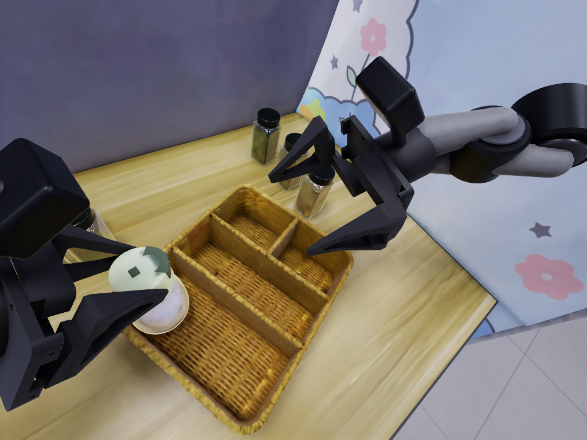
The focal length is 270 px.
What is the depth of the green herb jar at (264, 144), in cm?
53.0
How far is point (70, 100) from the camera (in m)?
0.383
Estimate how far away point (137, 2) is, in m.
0.351
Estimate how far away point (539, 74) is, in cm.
35.0
